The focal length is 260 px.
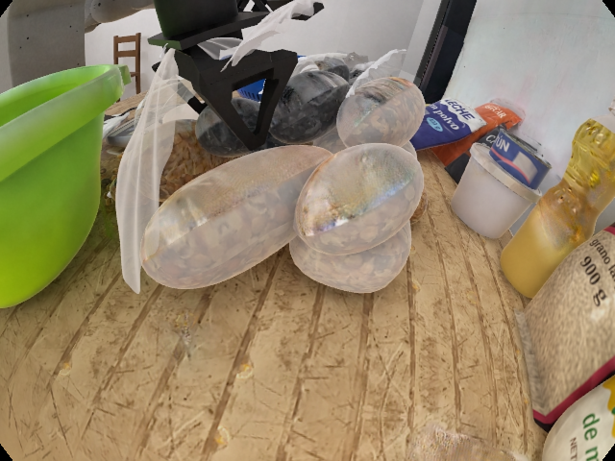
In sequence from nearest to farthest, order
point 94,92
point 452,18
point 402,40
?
point 94,92 < point 452,18 < point 402,40

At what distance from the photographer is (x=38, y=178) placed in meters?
0.087

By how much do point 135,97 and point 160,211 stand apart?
53.9 centimetres

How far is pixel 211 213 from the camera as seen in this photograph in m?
0.118

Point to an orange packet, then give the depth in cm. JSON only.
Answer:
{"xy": [451, 153], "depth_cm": 41.4}

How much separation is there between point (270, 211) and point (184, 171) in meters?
0.105

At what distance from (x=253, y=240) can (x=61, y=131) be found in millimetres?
125

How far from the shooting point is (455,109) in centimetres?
40.1

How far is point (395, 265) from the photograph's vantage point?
0.155 metres

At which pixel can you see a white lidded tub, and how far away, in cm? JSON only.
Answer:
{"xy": [481, 202], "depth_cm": 25.8}

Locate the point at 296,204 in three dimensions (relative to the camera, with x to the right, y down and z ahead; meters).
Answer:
(-0.006, -0.015, 0.141)

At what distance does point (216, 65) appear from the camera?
0.363ft

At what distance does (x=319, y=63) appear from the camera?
22.9cm

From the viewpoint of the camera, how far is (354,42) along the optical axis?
1544 millimetres

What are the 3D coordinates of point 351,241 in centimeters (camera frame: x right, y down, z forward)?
(2.2, 0.5, 12.7)

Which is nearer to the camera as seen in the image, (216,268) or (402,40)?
(216,268)

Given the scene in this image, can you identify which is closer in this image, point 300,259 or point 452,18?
point 300,259

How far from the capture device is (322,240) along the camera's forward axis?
0.428 feet

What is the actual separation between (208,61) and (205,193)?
0.241 feet
